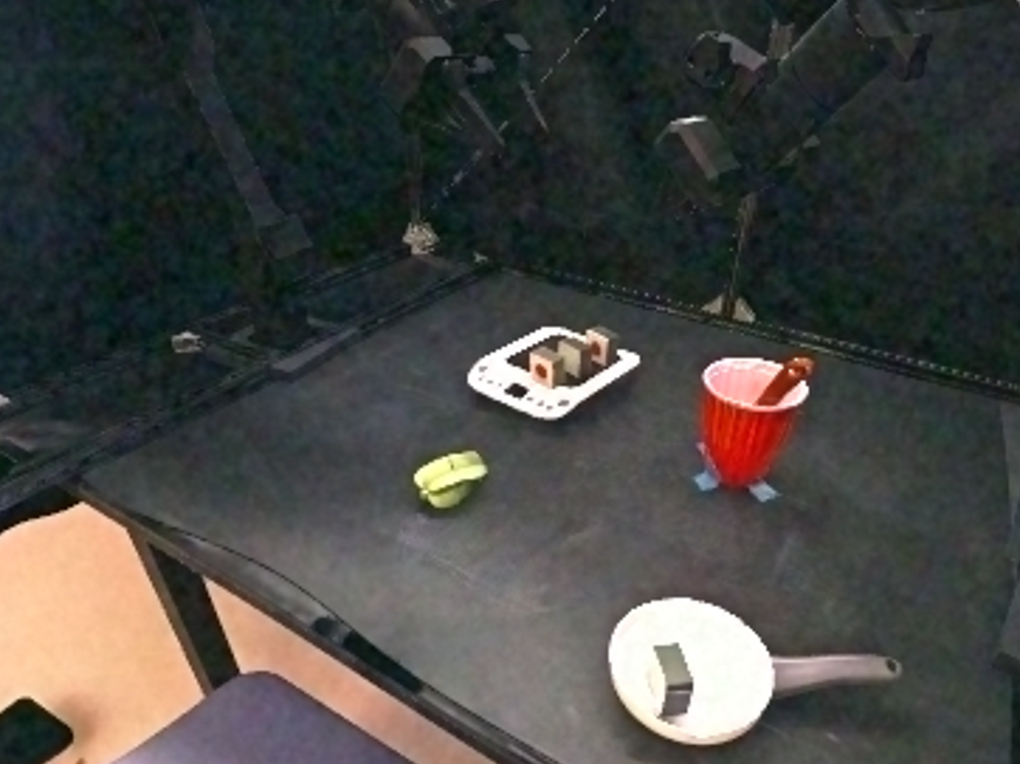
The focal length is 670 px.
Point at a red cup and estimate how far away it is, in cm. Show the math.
Position in the image: (765, 432)
Edge pixels: (735, 487), (759, 361)
Apparent size = √((759 - 735)² + (487 - 361)²) = 128 px
Real size ≈ 13.2 cm
Distance = focal length × real size / apparent size = 670 × 13.2 / 128 = 69.1 cm
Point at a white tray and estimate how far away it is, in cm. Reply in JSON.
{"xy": [505, 365], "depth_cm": 82.2}
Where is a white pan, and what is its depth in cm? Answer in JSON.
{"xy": [734, 686], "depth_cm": 49.5}
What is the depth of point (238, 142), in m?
0.77
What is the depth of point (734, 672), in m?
0.51
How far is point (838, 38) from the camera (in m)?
0.45
